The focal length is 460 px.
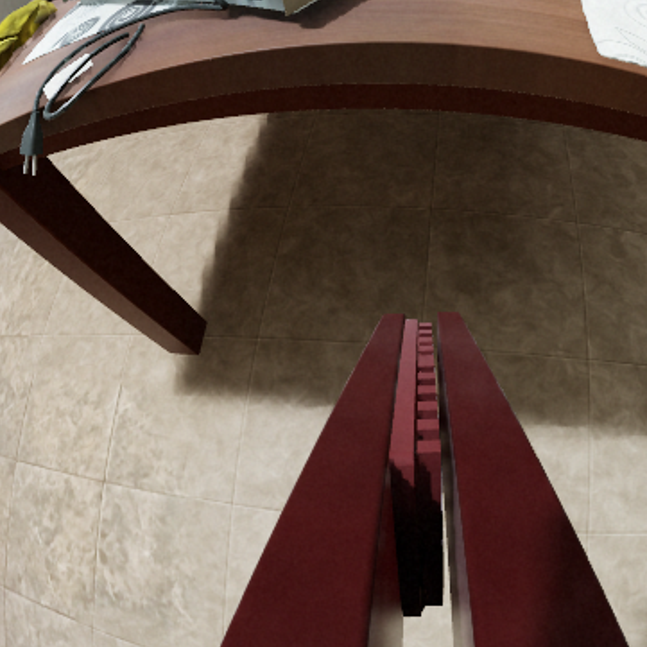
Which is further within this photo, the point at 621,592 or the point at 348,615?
the point at 621,592

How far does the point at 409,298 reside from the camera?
3.441 feet

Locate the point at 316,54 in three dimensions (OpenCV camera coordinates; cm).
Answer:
(-1.3, -17.4, 26.6)

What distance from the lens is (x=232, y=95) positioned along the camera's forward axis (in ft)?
1.288

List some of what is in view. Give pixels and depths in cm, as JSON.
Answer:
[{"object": "power cord", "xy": [27, 147], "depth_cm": 32.1}]

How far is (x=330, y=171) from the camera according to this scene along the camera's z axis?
126.8 cm

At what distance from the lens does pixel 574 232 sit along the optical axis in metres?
1.036

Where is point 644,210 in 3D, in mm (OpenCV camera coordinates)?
(855, -353, 1024)

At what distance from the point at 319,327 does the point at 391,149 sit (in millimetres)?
580

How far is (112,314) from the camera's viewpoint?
1.239m

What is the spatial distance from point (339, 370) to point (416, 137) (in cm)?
73.8

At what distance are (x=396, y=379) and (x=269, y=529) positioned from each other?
37.84 inches

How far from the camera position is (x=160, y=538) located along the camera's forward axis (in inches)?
37.32

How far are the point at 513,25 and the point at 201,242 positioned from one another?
111.9 centimetres

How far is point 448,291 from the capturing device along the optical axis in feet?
3.398

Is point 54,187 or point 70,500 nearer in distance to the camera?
point 54,187

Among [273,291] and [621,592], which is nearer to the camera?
[621,592]

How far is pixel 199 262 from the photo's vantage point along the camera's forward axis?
1.232 metres
